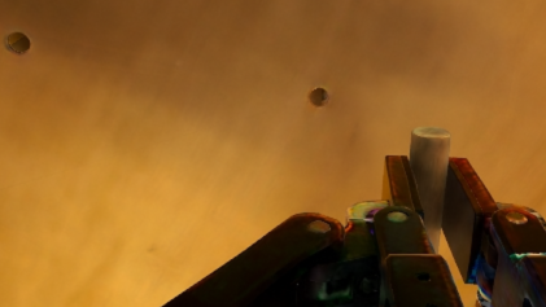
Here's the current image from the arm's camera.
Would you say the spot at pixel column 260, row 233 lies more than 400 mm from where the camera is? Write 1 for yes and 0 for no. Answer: 0
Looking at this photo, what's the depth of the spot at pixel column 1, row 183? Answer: 279 mm
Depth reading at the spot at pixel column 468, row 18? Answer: 243 mm
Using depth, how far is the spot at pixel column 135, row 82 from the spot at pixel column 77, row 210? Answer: 74 mm
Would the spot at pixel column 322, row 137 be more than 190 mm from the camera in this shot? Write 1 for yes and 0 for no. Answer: 1
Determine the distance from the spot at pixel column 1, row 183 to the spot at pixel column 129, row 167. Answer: 59 mm
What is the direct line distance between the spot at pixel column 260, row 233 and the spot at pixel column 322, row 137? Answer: 62 mm
